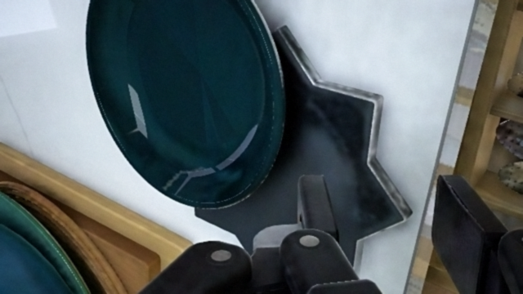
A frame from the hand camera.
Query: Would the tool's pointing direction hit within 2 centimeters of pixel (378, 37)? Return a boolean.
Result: False
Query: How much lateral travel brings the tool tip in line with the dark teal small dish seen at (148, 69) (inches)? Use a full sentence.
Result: To line the gripper up with the dark teal small dish seen at (148, 69), it needs to move 3.7 inches to the left.
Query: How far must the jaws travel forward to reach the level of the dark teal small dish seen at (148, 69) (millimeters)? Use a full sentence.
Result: To be level with the dark teal small dish seen at (148, 69), the gripper must still advance 157 millimeters.
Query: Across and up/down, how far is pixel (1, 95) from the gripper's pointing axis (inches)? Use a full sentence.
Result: The gripper should go 8.9 inches to the left and 1.5 inches down.
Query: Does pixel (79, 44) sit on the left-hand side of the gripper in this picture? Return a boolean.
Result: True
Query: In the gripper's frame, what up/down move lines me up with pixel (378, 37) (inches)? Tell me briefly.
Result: The gripper should go 1.3 inches up.
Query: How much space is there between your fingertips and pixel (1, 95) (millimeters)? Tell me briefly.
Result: The distance separating pixel (1, 95) from the fingertips is 359 millimeters.
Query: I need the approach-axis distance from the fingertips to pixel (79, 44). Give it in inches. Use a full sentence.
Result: The axial distance from the jaws to pixel (79, 44) is 8.3 inches.
